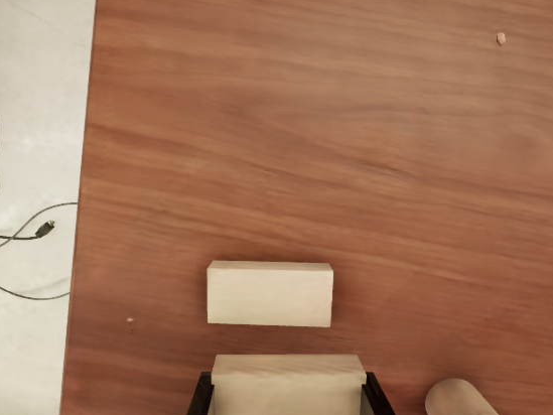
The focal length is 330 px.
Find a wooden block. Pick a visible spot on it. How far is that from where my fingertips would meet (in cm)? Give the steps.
Where the fingertips would meet: pixel (286, 385), depth: about 14.5 cm
Wooden block: pixel (330, 407), depth: about 13.0 cm
Forward = object depth - fingertip depth = 13.0 - 14.5 = -1.5 cm
Right of the fingertips: about 1.7 cm
Down from the fingertips: about 0.1 cm
Total distance = sqrt(forward^2 + right^2 + down^2) = sqrt((-1.5)^2 + 1.7^2 + 0.1^2) = 2.3 cm
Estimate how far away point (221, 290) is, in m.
0.159
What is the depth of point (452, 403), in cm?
16.4
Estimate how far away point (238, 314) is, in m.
0.161
